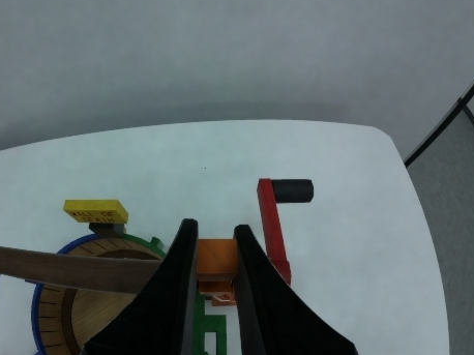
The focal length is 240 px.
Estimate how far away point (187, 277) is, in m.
0.070
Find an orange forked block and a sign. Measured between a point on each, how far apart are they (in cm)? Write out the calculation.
Orange forked block: at (218, 258), depth ≈ 9.1 cm
Sign: at (111, 214), depth ≈ 19.7 cm
Difference across the image ≈ 8.7 cm
Depth difference = 19.7 - 9.1 = 10.6 cm
Straight-line distance = √(difference across the image² + depth difference²) = √(8.7² + 10.6²) = 13.7 cm
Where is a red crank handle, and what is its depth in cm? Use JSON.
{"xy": [290, 191], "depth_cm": 19.2}
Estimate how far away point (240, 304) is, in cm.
8.7
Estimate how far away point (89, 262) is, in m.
0.153
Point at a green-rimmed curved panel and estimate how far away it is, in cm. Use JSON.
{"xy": [157, 245], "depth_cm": 27.9}
